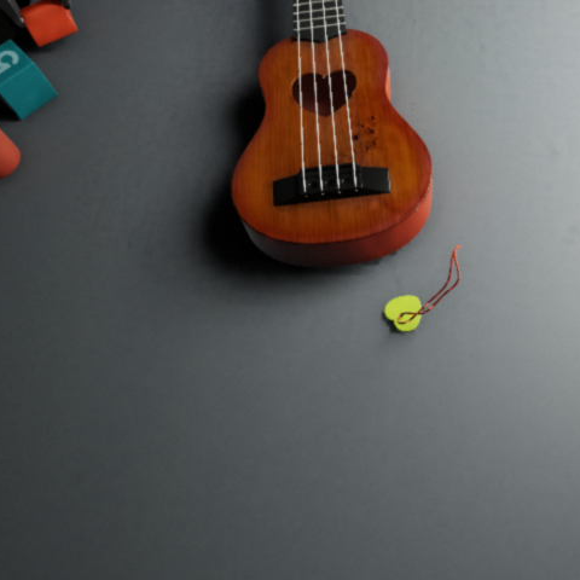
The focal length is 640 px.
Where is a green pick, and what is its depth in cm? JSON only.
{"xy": [412, 322], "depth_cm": 34.3}
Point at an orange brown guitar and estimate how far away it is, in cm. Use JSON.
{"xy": [338, 161], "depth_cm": 35.5}
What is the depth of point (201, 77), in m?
0.427
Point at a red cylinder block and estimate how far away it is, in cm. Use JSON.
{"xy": [47, 24], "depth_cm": 43.0}
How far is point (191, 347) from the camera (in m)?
0.348
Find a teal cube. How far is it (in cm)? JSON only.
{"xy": [23, 83], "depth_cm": 40.5}
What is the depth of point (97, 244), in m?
0.378
